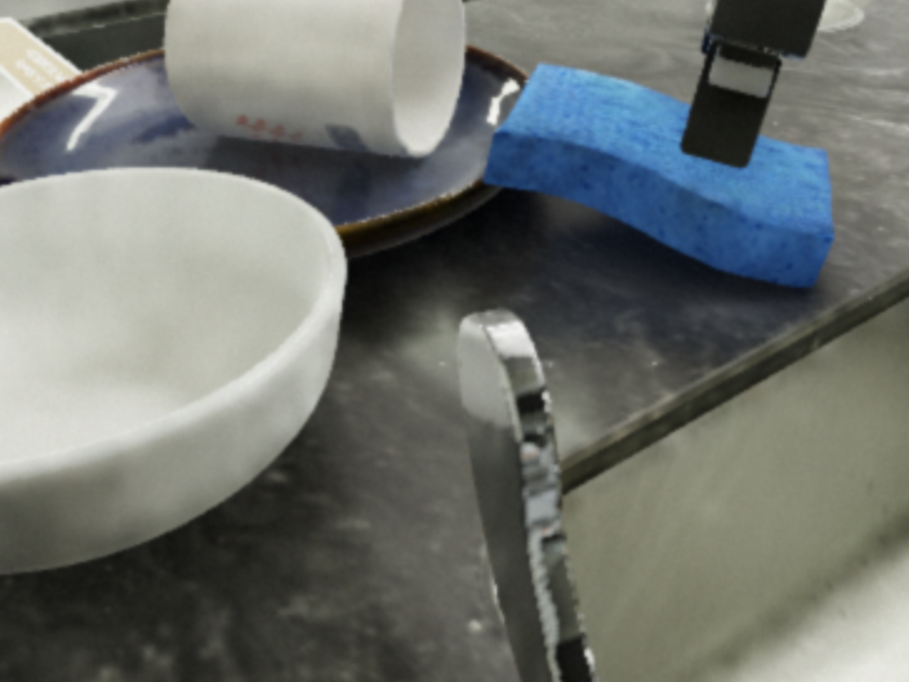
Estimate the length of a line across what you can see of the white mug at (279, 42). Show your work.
Actual span ≈ 12.3 cm
Edges: (165, 31), (464, 61)
Apparent span = √((464 - 165)² + (61 - 31)²) = 301 px
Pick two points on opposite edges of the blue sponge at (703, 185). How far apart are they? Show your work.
Actual span ≈ 11.2 cm
Edges: (509, 117), (833, 231)
Apparent span = √((833 - 509)² + (231 - 117)²) = 343 px
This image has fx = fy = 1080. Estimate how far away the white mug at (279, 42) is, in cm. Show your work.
Depth = focal length · actual span / apparent span = 1080 · 12.3 / 301 = 44.1 cm
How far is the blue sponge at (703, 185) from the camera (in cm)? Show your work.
Depth = focal length · actual span / apparent span = 1080 · 11.2 / 343 = 35.3 cm
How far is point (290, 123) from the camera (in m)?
0.420
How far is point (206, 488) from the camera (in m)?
0.227
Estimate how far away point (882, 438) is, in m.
0.398
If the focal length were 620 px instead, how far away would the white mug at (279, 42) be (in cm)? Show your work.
Depth = focal length · actual span / apparent span = 620 · 12.3 / 301 = 25.3 cm
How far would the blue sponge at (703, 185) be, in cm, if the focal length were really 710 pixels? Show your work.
Depth = focal length · actual span / apparent span = 710 · 11.2 / 343 = 23.2 cm
